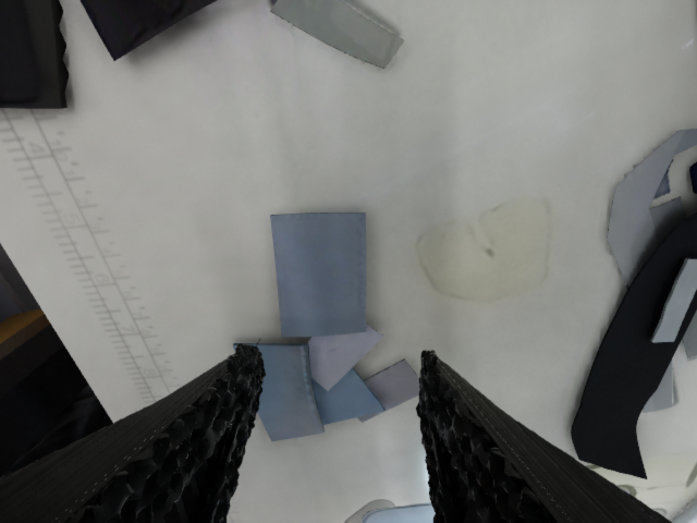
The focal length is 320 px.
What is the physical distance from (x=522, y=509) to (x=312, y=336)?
0.358 feet

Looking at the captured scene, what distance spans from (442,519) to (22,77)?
170mm

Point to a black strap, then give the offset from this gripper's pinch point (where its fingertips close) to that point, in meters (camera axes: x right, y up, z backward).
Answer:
[653,296], offset (0.135, 0.017, -0.040)

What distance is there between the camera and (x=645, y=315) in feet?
0.47

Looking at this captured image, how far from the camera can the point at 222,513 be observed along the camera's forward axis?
7.4cm

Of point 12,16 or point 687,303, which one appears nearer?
point 12,16

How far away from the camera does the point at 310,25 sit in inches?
3.82

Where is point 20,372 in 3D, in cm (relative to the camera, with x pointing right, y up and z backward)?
(-23.6, -7.9, -22.9)

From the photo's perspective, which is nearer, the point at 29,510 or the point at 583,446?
the point at 29,510

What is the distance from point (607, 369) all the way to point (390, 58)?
0.17m

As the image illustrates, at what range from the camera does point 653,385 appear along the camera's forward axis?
160mm

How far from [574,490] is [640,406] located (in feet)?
0.60

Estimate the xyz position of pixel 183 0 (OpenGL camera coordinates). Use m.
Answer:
(-0.046, 0.073, -0.089)

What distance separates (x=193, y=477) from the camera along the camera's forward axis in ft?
0.22

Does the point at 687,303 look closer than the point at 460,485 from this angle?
No

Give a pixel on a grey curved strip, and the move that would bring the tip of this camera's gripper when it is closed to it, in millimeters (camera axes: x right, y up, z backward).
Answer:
[642, 232], offset (120, 44, -30)

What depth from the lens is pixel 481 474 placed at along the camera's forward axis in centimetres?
5.2

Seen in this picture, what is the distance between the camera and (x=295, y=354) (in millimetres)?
146

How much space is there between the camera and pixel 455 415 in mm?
66
